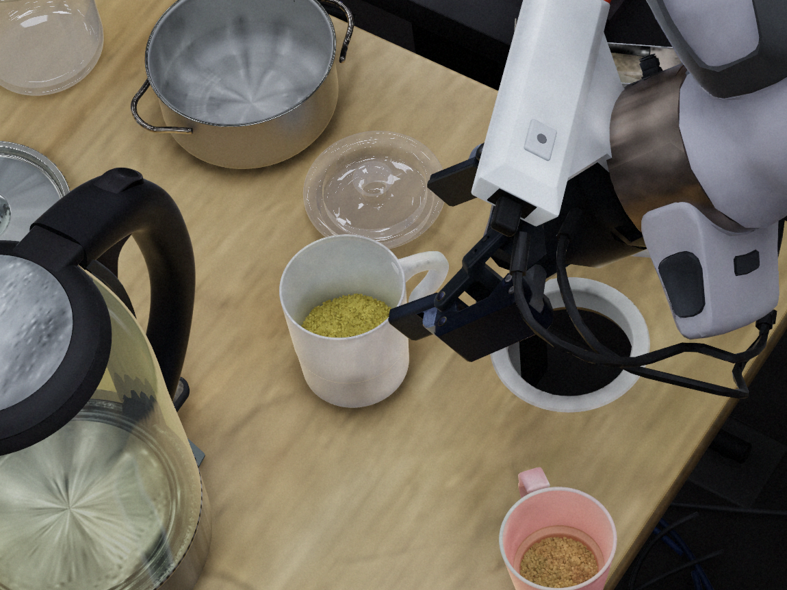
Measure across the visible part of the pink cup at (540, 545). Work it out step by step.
True size ~ 6.2 cm
Edges: (499, 532), (609, 568)
Size in the image = sqrt((609 - 499)**2 + (568 - 532)**2) = 116 px
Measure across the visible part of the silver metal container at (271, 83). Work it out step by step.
True size ~ 12.5 cm
Edges: (146, 45), (338, 96)
Size in the image = sqrt((338 - 146)**2 + (96 - 45)**2) = 199 px
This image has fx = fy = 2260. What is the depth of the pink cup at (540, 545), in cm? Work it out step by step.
Distance = focal length * true size / size in the image = 2260 * 6.2 / 116 = 120.8 cm
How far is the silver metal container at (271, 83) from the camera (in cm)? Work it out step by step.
Distance = focal length * true size / size in the image = 2260 * 12.5 / 199 = 142.0 cm
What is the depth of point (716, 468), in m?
2.136
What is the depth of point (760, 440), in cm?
214.6
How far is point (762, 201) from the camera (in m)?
1.058
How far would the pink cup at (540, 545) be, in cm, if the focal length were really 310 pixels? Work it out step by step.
Distance = focal length * true size / size in the image = 310 * 6.2 / 116 = 16.6 cm
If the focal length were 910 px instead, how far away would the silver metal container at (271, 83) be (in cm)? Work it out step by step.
Distance = focal length * true size / size in the image = 910 * 12.5 / 199 = 57.2 cm
